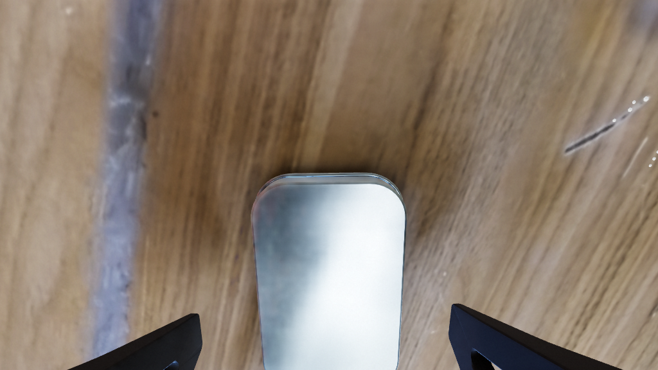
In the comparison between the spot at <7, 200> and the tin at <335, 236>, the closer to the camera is the tin at <335, 236>.
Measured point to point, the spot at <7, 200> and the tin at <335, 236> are 6.1 in apart.
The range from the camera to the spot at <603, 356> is 5.6 in.
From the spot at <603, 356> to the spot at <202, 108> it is 9.3 in.
